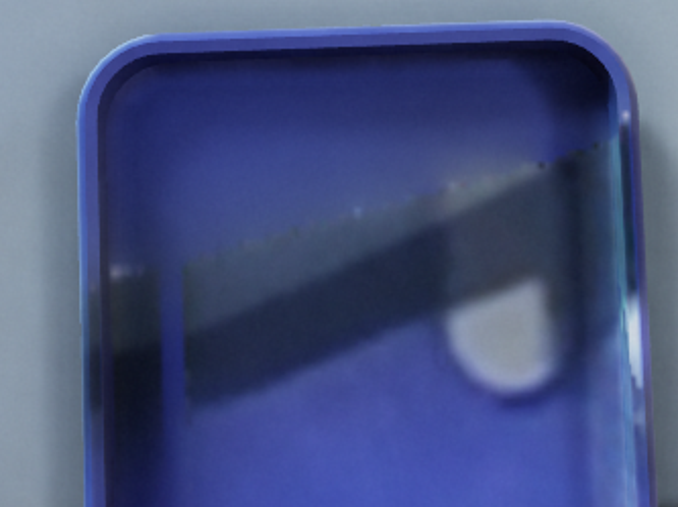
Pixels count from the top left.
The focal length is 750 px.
At what distance from the camera does the spot at [589, 194] appear? In centimeters, please.
=> around 11.0 cm
Estimate the camera's range to the spot at [336, 436]. In centimeters, please.
=> around 10.8 cm
Calculate the distance from the spot at [336, 436] to the spot at [589, 194]. In centimeters, please.
=> around 5.2 cm
Depth reading at the spot at [249, 501]? In centimeters, please.
=> around 10.8 cm
